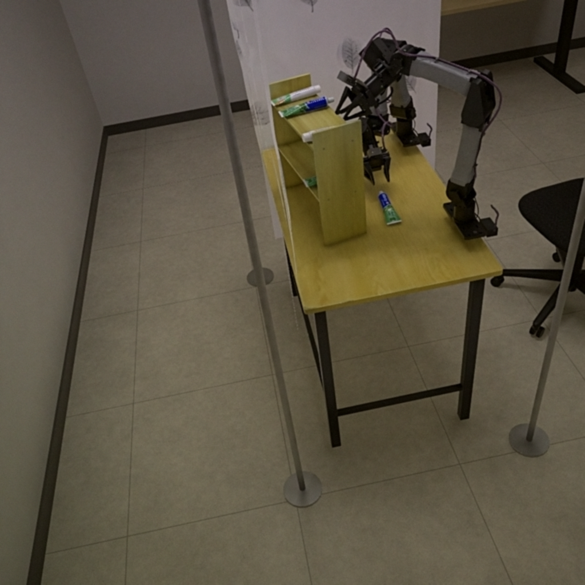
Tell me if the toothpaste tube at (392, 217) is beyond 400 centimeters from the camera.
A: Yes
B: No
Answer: B
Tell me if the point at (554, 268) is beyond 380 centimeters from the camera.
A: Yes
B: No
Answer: B
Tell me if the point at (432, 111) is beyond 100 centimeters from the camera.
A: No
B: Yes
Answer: B
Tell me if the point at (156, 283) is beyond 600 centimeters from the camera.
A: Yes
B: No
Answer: B
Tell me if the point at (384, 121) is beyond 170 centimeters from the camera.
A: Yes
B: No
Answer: A
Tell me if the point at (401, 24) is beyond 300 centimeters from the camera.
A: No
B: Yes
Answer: A
